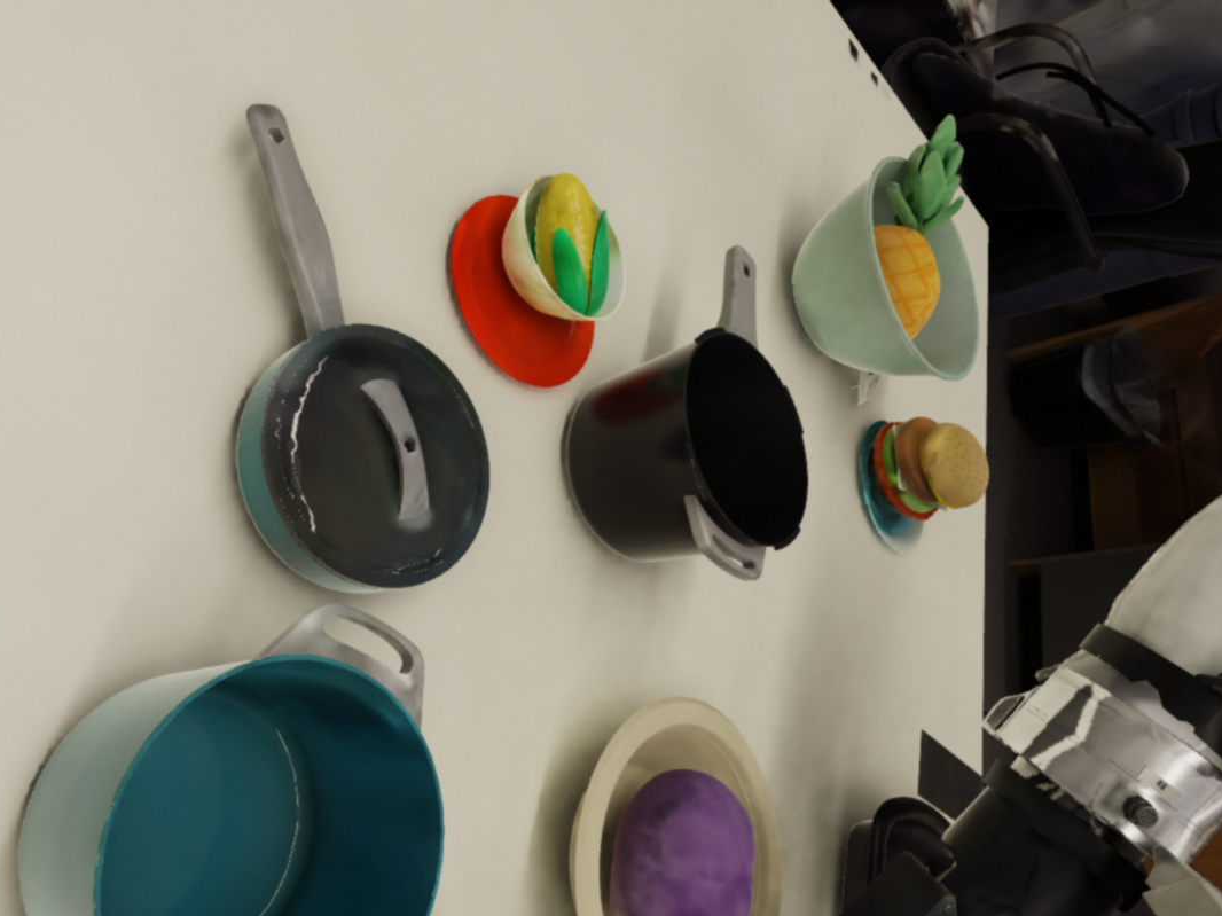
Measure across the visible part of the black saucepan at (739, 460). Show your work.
True span ≈ 12.0 cm
Edge pixels: (642, 364), (801, 521)
Span in pixels = √((801 - 642)² + (521 - 364)²) = 223 px
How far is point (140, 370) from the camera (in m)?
0.360
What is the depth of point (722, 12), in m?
0.736
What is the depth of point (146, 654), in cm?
34.0
